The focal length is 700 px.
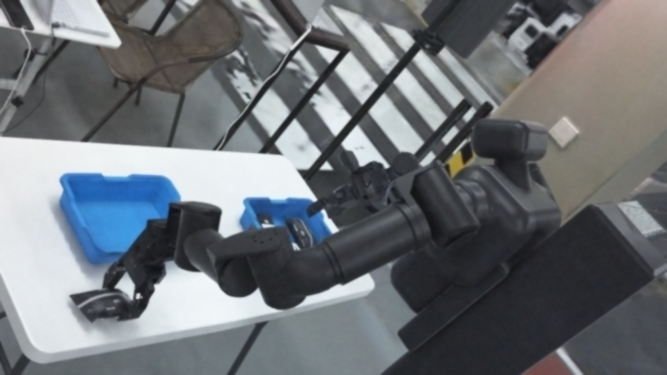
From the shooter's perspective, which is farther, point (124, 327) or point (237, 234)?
point (124, 327)

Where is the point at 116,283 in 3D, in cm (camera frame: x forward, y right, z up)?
(152.5, -47.0, -20.8)

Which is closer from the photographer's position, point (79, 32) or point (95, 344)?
point (95, 344)

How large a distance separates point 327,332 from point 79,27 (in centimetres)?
172.0

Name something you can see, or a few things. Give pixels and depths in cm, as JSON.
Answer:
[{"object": "black phone", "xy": [12, 10], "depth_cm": 217.2}, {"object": "black pouch", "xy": [115, 303], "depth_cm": 147.5}, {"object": "chair", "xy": [169, 69], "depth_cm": 320.1}]

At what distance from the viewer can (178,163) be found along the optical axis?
6.787 ft

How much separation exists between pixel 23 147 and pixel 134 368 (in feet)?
3.373

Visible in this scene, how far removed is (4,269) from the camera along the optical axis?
4.668ft

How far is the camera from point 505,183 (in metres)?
1.315

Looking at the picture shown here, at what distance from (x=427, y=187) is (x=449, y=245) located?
0.342 feet

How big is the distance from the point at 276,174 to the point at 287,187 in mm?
63

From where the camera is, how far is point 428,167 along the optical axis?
3.940 ft

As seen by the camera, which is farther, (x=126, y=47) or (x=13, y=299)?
(x=126, y=47)

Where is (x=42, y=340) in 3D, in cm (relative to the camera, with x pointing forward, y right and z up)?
(136.2, -56.5, -29.7)

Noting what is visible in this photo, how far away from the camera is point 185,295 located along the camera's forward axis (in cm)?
169.9

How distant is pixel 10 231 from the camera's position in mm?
1501

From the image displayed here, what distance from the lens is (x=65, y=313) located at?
1441 mm

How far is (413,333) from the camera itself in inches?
55.29
